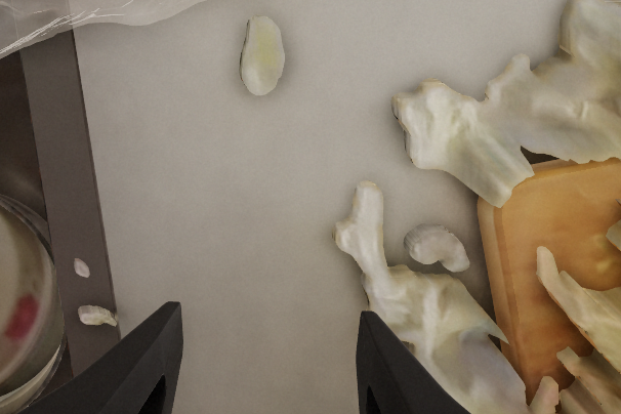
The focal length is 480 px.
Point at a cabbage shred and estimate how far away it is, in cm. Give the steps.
Pixel: (259, 45)
Endpoints: (255, 95), (270, 19)
Size in pixels = √((270 - 255)² + (95 - 19)²) = 77 px
Actual size ≈ 3.0 cm
Depth = focal length · actual size / size in pixels = 480 · 3.0 / 77 = 18.7 cm
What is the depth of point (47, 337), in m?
0.358
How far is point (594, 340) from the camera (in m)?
0.166
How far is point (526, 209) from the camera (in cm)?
17.6
